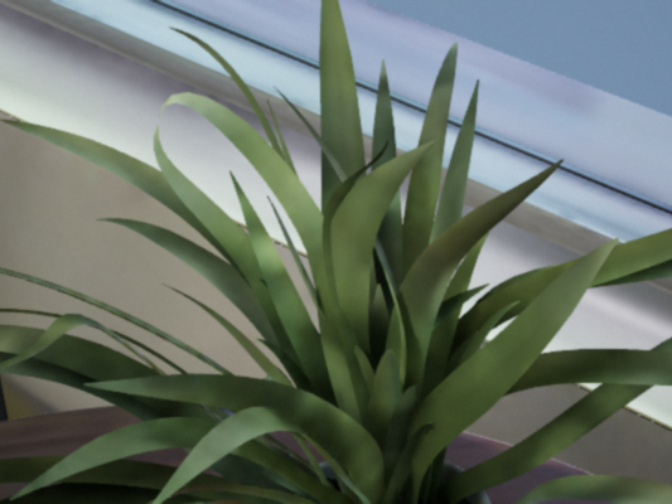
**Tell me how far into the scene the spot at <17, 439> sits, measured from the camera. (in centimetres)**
121.5

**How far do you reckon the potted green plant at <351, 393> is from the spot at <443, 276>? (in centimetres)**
7.9

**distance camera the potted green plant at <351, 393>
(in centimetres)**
90.9

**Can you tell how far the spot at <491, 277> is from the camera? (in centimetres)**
164.1

